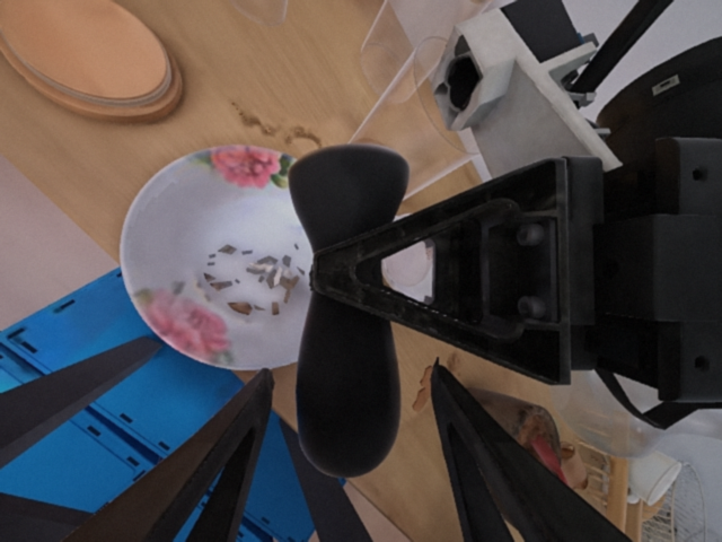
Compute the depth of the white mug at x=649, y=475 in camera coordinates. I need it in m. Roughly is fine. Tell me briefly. Around 0.43 m.
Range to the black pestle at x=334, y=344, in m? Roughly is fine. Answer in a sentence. It's about 0.08 m away.
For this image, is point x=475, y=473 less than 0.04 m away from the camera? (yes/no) No.
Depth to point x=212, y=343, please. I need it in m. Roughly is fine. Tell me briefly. About 0.18 m.
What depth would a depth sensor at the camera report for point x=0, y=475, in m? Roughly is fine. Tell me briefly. Roughly 0.47 m.
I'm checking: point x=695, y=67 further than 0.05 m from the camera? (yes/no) Yes.
